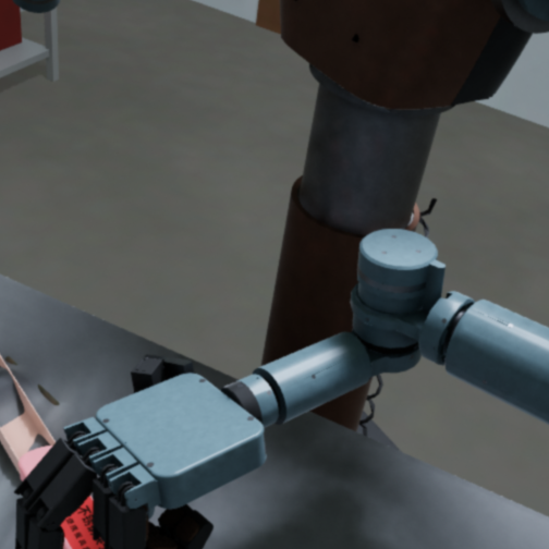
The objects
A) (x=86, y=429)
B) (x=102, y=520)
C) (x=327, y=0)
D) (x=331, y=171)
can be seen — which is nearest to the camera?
(x=102, y=520)

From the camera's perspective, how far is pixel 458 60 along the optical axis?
0.80 meters

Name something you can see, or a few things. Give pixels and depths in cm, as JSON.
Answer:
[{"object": "pale pink inner tray", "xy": [15, 440], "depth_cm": 79.2}]

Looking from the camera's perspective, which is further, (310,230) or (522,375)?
(310,230)

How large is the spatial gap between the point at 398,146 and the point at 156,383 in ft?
1.29

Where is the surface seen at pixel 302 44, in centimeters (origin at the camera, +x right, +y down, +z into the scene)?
(2.9, -23.0, 88.0)

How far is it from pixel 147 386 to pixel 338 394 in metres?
0.15

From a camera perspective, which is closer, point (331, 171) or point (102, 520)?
point (102, 520)

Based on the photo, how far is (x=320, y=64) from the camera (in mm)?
862

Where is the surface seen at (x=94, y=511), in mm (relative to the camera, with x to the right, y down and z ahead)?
(-127, 167, 587)

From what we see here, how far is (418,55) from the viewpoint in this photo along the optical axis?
77.5 cm

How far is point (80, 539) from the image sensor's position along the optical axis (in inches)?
27.02

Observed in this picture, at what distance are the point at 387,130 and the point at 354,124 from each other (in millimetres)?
35

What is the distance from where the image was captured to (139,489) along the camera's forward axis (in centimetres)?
54.9

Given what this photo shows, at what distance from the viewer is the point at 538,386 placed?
1.933ft

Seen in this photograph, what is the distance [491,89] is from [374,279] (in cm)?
32.4

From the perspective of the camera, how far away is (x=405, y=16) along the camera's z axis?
29.77 inches

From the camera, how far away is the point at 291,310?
3.431ft
